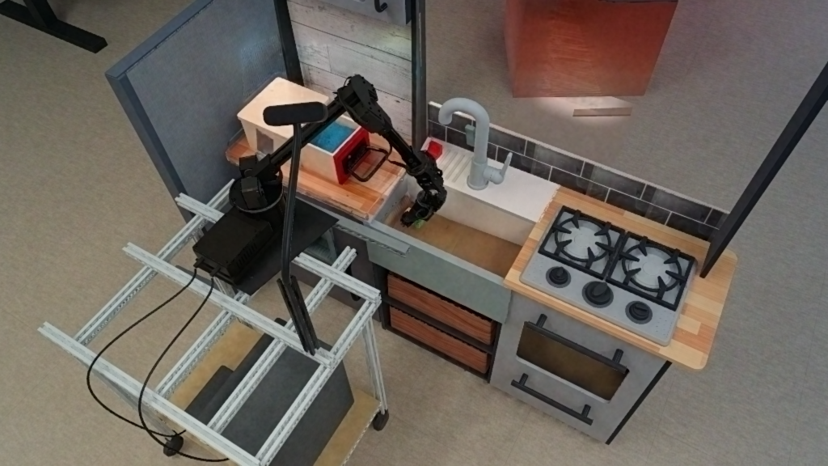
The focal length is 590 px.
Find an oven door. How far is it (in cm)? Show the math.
Pixel: (538, 356)
Opposite edges: (499, 339), (635, 401)
Apparent size = sqrt((635 - 499)^2 + (401 - 339)^2) = 149 px
Actual size ≈ 31.0 cm
Depth = focal length * actual size / apparent size = 590 * 31.0 / 149 = 122.8 cm
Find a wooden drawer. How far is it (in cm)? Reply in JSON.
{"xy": [342, 158], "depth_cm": 125.6}
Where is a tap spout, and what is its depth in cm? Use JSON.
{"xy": [449, 108], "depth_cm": 114.3}
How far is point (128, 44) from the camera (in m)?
2.539
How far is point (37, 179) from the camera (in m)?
2.072
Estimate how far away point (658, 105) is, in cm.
221.4
